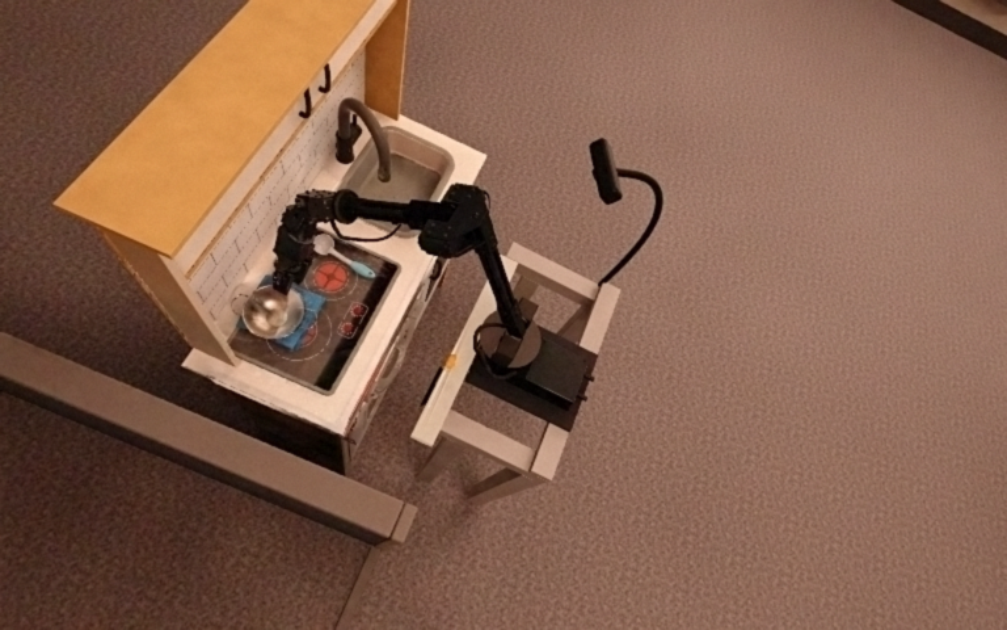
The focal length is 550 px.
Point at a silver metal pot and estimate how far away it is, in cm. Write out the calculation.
Pixel: (274, 311)
Endpoints: (265, 284), (282, 337)
Apparent size = √((282 − 265)² + (337 − 284)²) = 56 px
True size ≈ 9.3 cm
Distance = focal length × true size ÷ apparent size = 550 × 9.3 ÷ 56 = 91.3 cm
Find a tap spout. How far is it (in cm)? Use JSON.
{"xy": [359, 110], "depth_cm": 91.6}
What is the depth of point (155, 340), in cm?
148.4
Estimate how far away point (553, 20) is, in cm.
238.0
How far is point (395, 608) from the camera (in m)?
1.371
